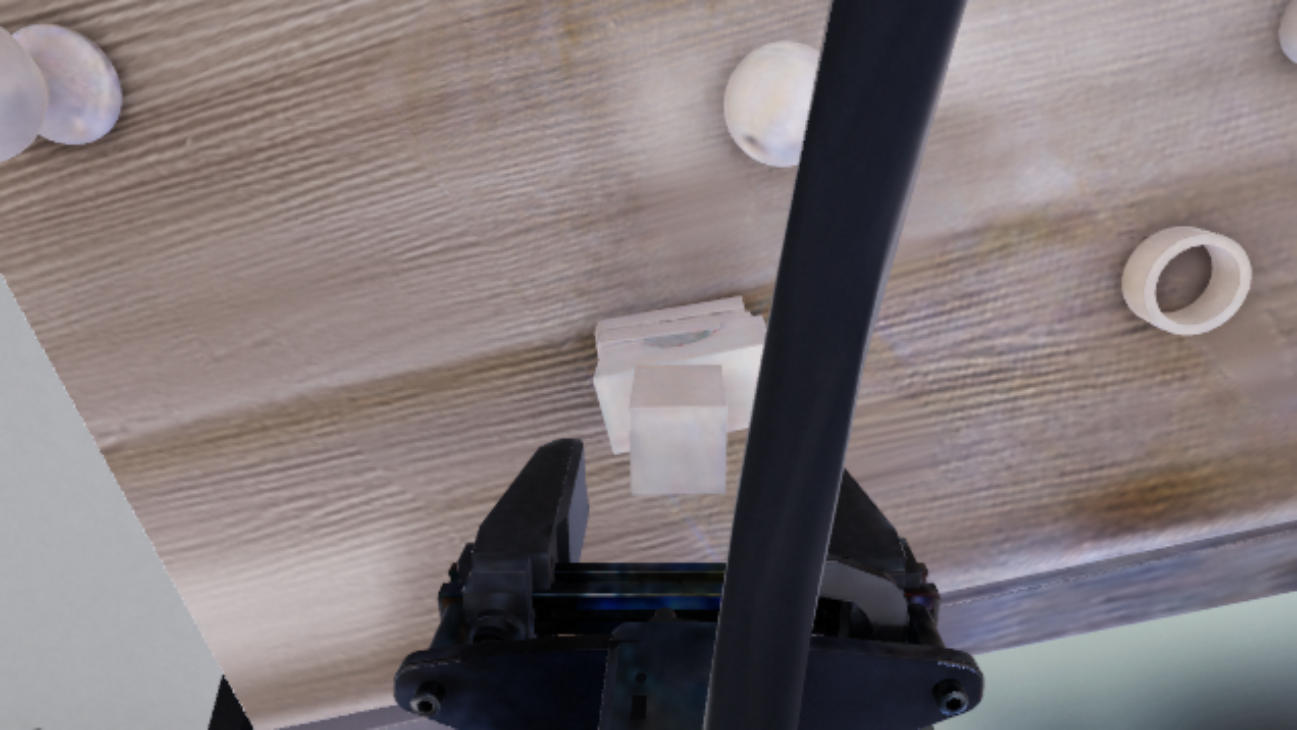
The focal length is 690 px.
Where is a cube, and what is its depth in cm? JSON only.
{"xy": [676, 412], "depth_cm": 20.0}
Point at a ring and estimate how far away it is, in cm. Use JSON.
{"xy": [1222, 306], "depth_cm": 27.3}
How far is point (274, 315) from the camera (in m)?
0.287
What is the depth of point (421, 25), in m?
0.255
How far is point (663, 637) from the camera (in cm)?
11.9
